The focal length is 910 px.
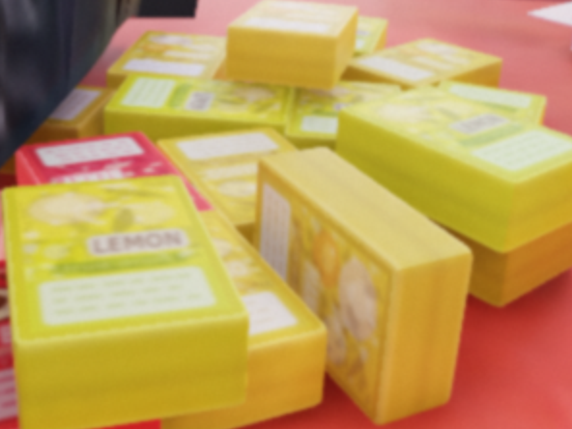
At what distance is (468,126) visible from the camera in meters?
0.101

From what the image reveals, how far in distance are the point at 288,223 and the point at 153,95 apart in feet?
0.155

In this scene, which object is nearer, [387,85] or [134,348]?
[134,348]

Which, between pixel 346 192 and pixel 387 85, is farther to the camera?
pixel 387 85

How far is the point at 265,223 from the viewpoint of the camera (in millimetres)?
93

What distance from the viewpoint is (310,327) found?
0.256 feet

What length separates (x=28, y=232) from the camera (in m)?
0.073

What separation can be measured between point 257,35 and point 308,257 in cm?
5.3

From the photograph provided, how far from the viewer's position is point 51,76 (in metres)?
0.111

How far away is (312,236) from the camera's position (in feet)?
0.278

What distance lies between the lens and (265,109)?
0.126 metres

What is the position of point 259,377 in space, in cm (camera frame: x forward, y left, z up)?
(7.7, 0.2, -1.4)

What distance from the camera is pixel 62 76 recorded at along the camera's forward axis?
113 millimetres

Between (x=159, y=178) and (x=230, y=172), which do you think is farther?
(x=230, y=172)

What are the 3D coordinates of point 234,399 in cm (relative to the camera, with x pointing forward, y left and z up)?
(6.7, 0.4, -1.4)

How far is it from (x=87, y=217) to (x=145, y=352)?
0.018 m
